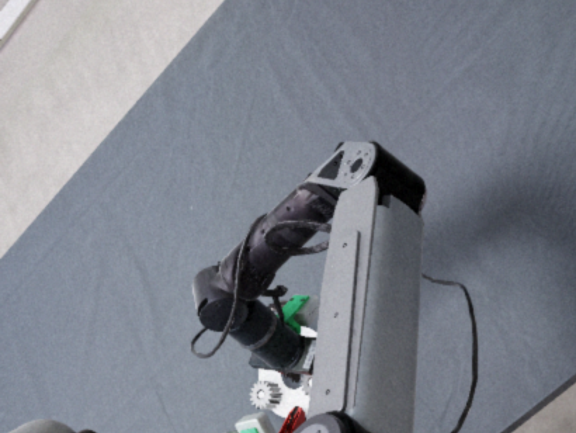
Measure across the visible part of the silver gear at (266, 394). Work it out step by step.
Actual size: about 4.1 cm
Endpoints: (266, 380), (266, 408)
Size in the image = 408 - 380 = 28 px
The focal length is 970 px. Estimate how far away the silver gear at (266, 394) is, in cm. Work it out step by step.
Distance from the camera = focal length * actual size / size in the image = 970 * 4.1 / 28 = 142.0 cm
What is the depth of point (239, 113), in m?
1.58
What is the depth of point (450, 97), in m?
1.36
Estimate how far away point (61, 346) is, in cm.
174.0
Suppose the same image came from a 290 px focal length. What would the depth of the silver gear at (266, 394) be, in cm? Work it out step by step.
Distance from the camera = focal length * actual size / size in the image = 290 * 4.1 / 28 = 42.5 cm
